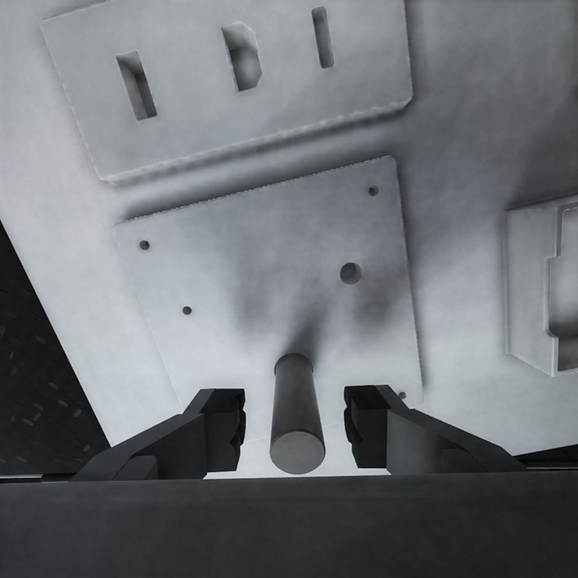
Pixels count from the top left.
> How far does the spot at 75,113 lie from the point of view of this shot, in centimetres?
Approx. 8.6 cm.
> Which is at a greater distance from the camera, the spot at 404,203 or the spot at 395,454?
The spot at 404,203.
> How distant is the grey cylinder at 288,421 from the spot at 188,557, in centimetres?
Approx. 4.7 cm.
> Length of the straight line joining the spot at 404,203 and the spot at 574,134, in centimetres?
Approx. 6.8 cm.
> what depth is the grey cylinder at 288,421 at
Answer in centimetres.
Approx. 7.1 cm.
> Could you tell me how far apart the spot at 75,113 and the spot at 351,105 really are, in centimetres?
Approx. 9.6 cm.
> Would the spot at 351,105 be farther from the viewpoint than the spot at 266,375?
No.
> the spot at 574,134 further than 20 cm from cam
No.
